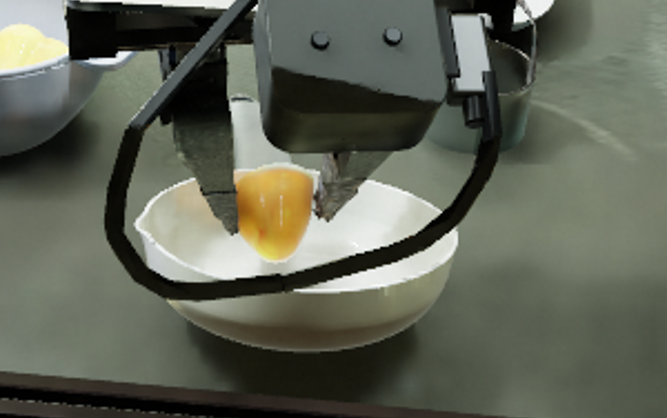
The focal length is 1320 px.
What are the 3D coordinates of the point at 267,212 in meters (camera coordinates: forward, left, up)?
(0.493, 0.025, -0.001)

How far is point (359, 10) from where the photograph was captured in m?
0.35

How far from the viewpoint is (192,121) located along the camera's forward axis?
43.7 cm

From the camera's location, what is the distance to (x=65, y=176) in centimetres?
56.9

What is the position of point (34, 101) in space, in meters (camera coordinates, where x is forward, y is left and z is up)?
(0.545, 0.124, 0.045)

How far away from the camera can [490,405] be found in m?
0.48

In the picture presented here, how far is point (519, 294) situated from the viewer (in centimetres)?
53.0

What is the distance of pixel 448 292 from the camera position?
528 millimetres

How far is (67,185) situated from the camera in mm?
564

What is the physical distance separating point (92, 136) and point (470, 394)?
0.720 feet

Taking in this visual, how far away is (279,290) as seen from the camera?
332mm

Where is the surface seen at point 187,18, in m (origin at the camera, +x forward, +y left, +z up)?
(0.427, 0.047, 0.062)

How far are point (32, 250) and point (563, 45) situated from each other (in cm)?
31.4

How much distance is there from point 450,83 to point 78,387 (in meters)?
0.17

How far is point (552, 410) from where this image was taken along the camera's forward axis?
1.572 feet
